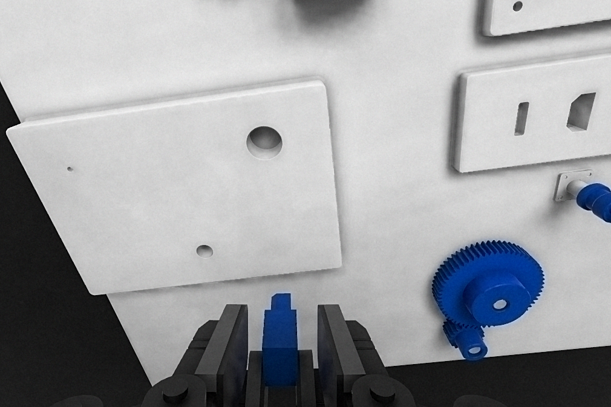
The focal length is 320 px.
What's the actual width across the large blue gear located at 475,285? Reply in plain English. A gripper closing on the large blue gear located at 475,285 needs an opening of about 0.061m.
Would you mind estimating how wide the blue rectangular plug is? Reply in plain English. The blue rectangular plug is roughly 0.012m across.
How far from the blue rectangular plug located at 279,367 is the small blue gear located at 458,335? Reply in plain English. The small blue gear located at 458,335 and the blue rectangular plug located at 279,367 are 0.153m apart.
Estimate the camera's range to the blue rectangular plug. Reply in plain English. The distance from the camera to the blue rectangular plug comes out to 0.114m.
